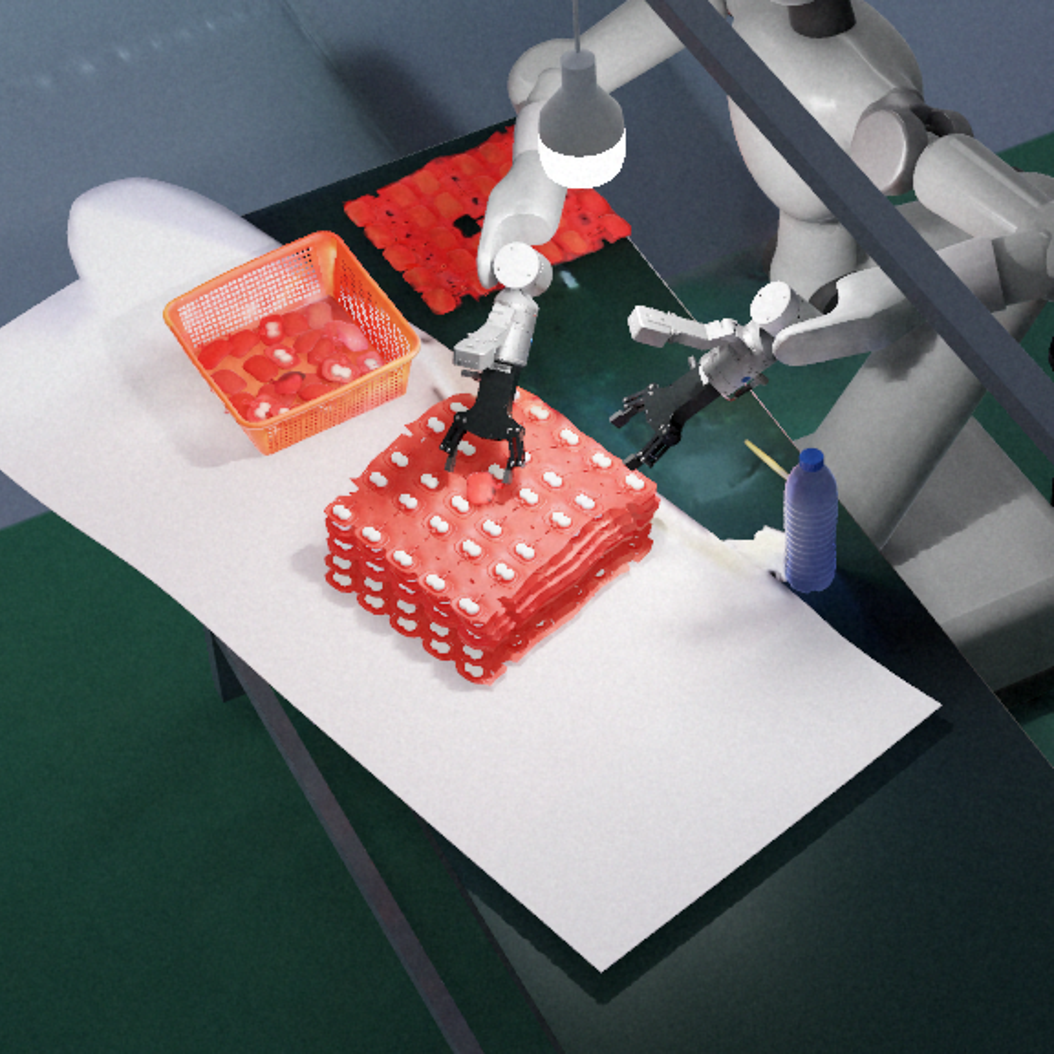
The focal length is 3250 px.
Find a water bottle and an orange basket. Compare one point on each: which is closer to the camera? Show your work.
Water bottle: pixel (817, 509), depth ≈ 400.3 cm
Orange basket: pixel (328, 277), depth ≈ 452.2 cm
Compare the depths: 400.3 < 452.2
Answer: water bottle
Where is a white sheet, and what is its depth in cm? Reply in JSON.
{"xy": [143, 235], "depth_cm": 464.3}
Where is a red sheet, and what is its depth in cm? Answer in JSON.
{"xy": [425, 255], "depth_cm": 461.9}
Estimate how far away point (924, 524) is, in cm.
488.6
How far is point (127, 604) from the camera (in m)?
5.29
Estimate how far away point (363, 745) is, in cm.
398.5
